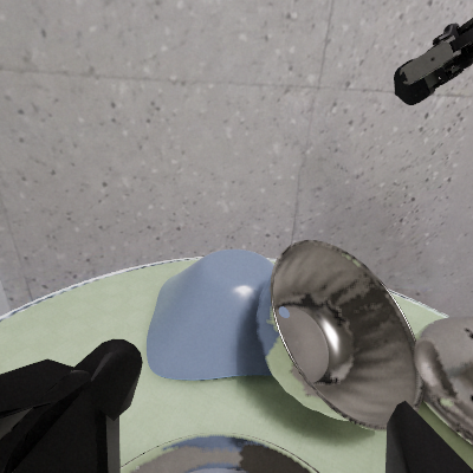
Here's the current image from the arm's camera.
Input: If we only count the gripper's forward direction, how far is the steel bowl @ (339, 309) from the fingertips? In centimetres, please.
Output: The steel bowl @ (339, 309): 20.0 centimetres.
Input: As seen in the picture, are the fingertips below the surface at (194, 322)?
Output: Yes.
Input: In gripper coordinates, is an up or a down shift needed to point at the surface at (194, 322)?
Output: It's down.
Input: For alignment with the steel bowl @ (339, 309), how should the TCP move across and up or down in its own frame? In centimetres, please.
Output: Move 9.8 centimetres right and 4.4 centimetres down.
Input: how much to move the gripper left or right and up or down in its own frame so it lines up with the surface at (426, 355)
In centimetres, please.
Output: Go 13.7 centimetres right and 5.3 centimetres down.
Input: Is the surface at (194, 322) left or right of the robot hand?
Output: It's left for the surface at (194, 322).
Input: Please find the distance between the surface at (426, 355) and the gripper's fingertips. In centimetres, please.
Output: Estimated at 19.5 centimetres.
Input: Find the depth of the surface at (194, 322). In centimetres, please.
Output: The surface at (194, 322) sits about 24.9 centimetres away.
